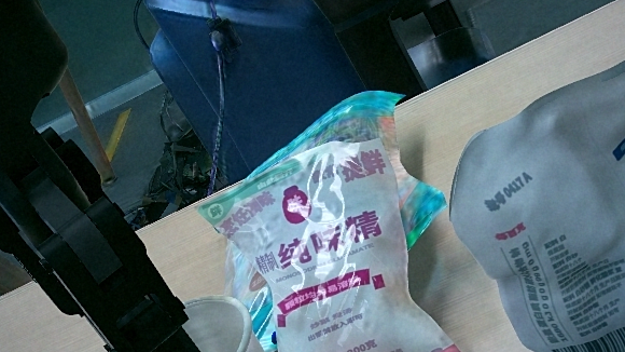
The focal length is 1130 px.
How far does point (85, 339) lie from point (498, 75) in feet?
1.232

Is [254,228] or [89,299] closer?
[89,299]

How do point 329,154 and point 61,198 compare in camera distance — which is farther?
point 329,154

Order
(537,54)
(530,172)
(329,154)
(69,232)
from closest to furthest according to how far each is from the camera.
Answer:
(69,232)
(530,172)
(329,154)
(537,54)

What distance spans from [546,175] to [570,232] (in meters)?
0.025

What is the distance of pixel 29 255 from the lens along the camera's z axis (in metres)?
0.358

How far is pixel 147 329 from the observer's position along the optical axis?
1.157 ft

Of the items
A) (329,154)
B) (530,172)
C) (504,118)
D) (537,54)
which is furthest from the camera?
(537,54)

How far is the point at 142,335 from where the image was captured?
1.155 ft

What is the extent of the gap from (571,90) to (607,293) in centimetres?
8.7

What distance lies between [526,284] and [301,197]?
22.5 centimetres

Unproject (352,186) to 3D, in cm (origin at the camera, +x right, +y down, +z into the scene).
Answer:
(2.3, 0.6, 65.4)

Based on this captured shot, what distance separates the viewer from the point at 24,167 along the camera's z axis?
1.104 feet

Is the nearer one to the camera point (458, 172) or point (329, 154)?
point (458, 172)

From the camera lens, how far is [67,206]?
1.079ft

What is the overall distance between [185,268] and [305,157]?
0.777 ft

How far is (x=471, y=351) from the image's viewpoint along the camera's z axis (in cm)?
61.7

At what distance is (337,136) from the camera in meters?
0.778

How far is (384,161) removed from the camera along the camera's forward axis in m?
0.658

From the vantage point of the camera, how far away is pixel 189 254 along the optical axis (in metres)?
0.889

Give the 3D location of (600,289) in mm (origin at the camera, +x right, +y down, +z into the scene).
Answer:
(117, 46, 457)

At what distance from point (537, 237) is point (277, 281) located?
0.738 ft

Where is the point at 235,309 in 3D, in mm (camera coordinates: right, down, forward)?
(-29, 50, 424)
